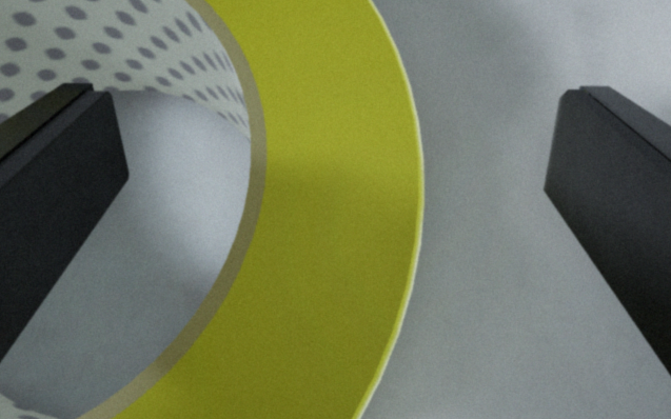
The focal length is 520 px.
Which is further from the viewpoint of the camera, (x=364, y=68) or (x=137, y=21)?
(x=137, y=21)

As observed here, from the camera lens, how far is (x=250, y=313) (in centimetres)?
6.7

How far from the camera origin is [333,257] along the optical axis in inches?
2.72

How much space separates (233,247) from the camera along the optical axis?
0.07m

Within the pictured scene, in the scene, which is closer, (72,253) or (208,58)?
(72,253)

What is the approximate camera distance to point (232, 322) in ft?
0.22

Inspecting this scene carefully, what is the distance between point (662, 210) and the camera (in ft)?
0.17

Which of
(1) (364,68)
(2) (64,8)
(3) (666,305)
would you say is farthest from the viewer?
(2) (64,8)

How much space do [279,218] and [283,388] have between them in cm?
2.2

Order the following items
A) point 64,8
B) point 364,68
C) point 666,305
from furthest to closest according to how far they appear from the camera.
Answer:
point 64,8
point 364,68
point 666,305

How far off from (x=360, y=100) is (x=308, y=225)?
0.067 ft

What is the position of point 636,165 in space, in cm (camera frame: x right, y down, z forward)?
(3.2, -0.5, 5.5)

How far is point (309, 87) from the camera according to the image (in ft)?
0.25

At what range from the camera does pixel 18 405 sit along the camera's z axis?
107 millimetres

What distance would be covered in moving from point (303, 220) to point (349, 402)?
0.02 metres

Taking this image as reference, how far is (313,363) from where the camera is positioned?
2.57 inches

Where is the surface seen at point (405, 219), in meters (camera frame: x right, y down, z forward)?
(0.009, 0.001, 0.071)

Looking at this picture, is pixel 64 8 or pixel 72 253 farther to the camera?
pixel 64 8

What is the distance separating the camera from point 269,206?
71mm

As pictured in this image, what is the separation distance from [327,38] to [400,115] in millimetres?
17

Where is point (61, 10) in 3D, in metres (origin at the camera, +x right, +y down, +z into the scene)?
(-0.053, -0.038, 0.098)

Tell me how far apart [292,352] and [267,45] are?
4.5 cm
